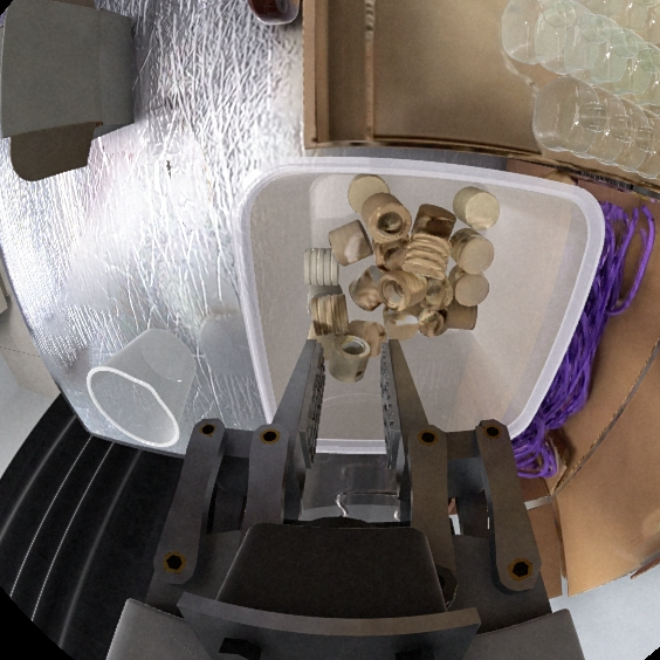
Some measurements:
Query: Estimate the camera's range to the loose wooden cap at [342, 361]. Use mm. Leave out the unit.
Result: 148
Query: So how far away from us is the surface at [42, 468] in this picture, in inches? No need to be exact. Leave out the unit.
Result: 26
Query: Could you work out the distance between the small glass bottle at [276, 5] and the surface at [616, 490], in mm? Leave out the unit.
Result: 331
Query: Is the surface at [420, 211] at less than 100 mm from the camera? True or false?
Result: false
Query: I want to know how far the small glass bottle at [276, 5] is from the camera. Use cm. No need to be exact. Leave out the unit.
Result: 8
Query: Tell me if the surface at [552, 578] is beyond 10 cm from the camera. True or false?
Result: true
